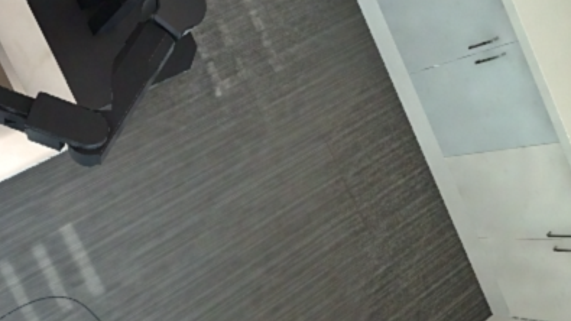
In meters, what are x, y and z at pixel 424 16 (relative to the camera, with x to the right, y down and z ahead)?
(0.555, -0.583, 2.862)

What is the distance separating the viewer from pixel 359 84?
3.090 m

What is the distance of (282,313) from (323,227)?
0.399 m

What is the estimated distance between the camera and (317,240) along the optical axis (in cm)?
291.0

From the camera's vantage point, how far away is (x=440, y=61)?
2.902m

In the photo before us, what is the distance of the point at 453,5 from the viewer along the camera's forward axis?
8.933ft

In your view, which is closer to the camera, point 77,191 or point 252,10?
point 77,191

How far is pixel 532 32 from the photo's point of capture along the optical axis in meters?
2.479

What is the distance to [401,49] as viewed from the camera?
304.8 centimetres

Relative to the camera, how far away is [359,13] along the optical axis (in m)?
3.125

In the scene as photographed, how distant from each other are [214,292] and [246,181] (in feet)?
1.515

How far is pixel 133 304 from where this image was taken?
8.172ft

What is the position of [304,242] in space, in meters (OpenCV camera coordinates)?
(0.074, 0.341, 2.878)

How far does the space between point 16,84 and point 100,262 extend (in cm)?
101.5

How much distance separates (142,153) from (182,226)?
32.1 cm

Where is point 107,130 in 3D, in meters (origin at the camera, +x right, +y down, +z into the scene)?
(-0.364, -0.061, 1.369)

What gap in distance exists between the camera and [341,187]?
2.996 m

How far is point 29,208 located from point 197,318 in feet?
2.515

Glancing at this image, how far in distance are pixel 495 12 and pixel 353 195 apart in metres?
0.937
